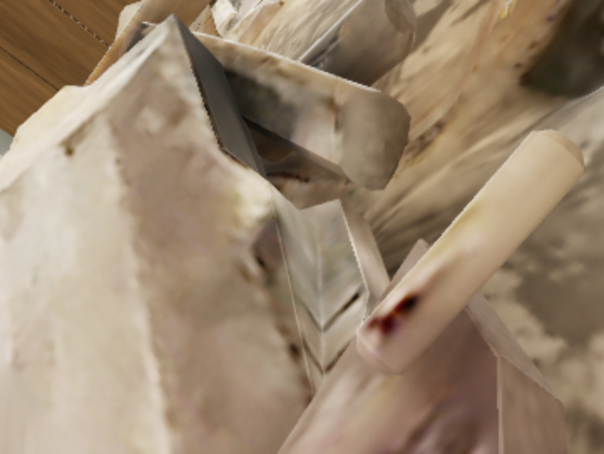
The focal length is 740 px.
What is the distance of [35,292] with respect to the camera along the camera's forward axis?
169 millimetres

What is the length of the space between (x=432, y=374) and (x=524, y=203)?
26 millimetres

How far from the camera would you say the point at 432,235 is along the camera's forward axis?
18.2 cm

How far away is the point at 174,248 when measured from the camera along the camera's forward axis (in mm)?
155

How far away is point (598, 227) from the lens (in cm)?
14.0

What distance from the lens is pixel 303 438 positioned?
11.2 centimetres

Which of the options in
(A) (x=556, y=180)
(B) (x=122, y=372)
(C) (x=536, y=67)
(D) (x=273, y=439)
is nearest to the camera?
(A) (x=556, y=180)

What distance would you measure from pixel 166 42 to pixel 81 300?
2.71 inches

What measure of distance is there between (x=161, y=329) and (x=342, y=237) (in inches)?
1.66

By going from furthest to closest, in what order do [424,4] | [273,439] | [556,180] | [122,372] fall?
[424,4]
[122,372]
[273,439]
[556,180]

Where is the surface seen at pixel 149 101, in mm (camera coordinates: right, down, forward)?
(-37, -31, 179)

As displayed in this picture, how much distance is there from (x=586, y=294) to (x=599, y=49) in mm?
85

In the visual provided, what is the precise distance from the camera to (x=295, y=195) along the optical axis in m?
0.238

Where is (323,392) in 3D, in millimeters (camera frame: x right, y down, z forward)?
(3, 26, 115)

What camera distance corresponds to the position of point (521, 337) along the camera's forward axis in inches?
5.46

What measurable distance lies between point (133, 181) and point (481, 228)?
3.94 inches

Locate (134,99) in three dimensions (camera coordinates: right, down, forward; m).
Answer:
(-0.042, -0.032, 0.182)

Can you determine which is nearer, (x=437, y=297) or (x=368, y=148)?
(x=437, y=297)

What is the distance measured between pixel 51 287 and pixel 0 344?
0.057ft

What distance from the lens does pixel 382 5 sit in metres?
0.178

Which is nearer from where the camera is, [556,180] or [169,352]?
[556,180]

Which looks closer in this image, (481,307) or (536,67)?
(481,307)

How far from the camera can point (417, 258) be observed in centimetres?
11.6
